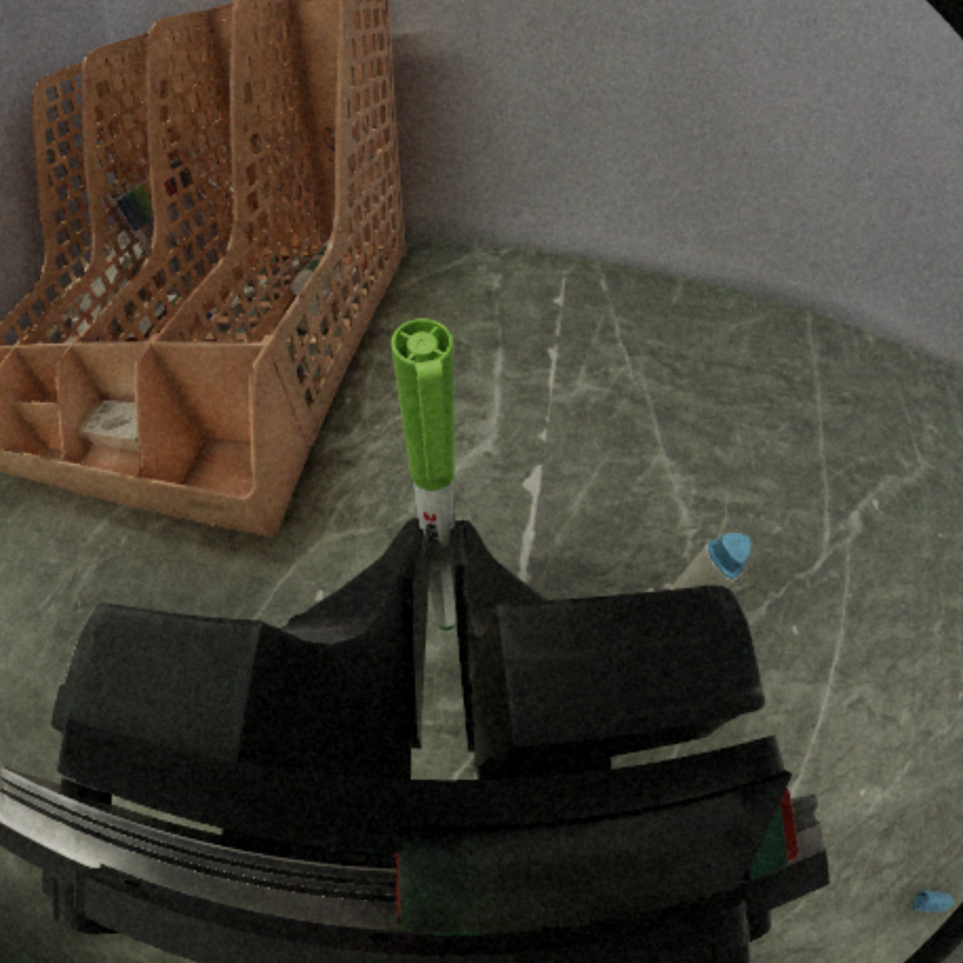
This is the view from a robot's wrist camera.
Query: The orange divided rack at (x=230, y=395) or the green pen cap at (x=430, y=411), farther from camera?
Result: The orange divided rack.
Query: Not the length, the width: how wide is the green pen cap at (x=430, y=411)?
Result: 0.4 inches.
